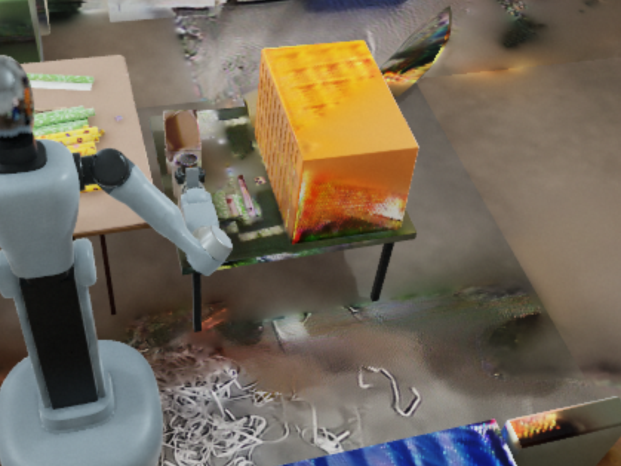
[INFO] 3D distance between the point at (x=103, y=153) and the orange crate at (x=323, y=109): 1.03 m
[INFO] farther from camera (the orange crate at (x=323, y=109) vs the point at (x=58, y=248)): the orange crate at (x=323, y=109)
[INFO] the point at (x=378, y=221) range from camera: 2.98 m
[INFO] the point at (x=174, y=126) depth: 3.11 m
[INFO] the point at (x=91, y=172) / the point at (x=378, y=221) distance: 1.28 m
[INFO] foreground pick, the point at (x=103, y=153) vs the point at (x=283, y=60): the point at (x=103, y=153)
